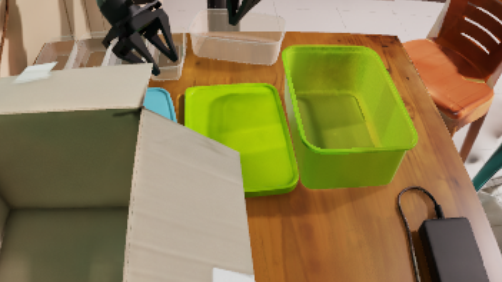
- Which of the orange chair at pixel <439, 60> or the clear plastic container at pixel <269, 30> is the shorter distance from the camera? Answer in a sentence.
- The clear plastic container is nearer.
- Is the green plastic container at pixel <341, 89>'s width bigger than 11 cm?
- yep
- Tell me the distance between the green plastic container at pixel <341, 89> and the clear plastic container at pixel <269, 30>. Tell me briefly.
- Around 20.7 cm.
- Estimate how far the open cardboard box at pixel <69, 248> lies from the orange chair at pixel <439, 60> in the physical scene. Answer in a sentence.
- That's roughly 136.6 cm.
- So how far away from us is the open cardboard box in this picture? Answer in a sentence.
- I'd estimate 49.4 cm.
